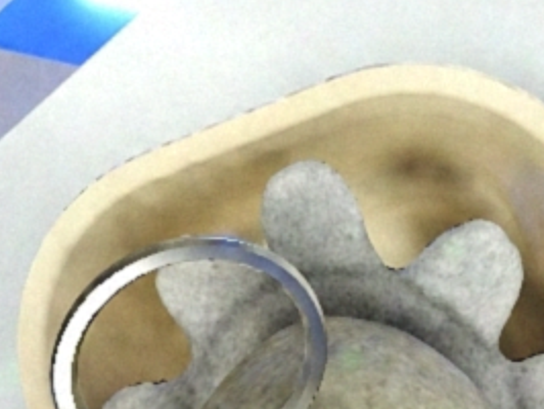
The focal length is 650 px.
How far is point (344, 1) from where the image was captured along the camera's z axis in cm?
15.8

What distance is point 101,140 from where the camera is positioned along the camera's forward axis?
0.593 ft

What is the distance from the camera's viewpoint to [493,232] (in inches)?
3.93

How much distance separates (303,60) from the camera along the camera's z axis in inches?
6.41

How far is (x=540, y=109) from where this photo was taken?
0.330 ft

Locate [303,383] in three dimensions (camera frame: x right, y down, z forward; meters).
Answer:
(0.004, 0.018, 0.068)

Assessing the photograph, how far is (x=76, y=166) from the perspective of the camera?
184mm

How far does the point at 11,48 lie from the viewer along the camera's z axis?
512mm

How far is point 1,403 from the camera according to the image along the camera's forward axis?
19.5 centimetres

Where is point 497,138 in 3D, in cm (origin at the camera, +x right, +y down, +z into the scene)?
(4.1, -1.2, 11.0)

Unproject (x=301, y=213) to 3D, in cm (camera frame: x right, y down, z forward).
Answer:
(0.6, 0.1, 10.9)

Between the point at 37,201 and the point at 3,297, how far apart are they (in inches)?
1.07

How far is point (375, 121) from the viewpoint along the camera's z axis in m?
0.119
